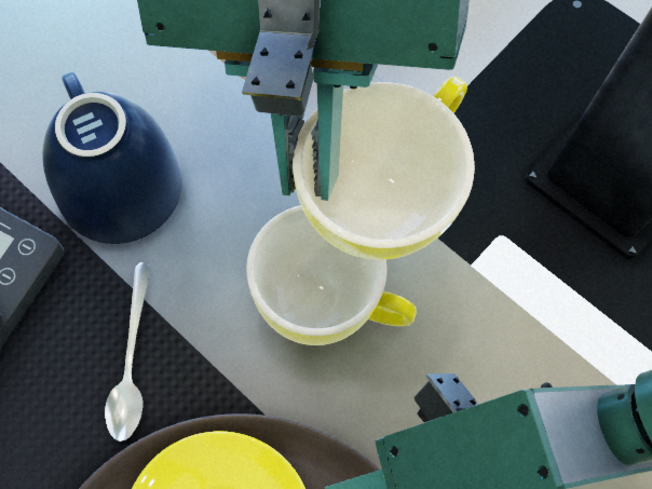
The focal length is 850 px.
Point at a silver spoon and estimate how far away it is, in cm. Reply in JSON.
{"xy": [119, 417], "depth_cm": 60.3}
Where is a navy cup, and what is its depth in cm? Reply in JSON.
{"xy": [105, 190], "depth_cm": 58.1}
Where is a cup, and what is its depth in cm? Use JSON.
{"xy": [283, 279], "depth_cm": 61.7}
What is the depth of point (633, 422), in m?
0.39
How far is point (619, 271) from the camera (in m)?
1.10
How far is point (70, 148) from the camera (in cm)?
56.4
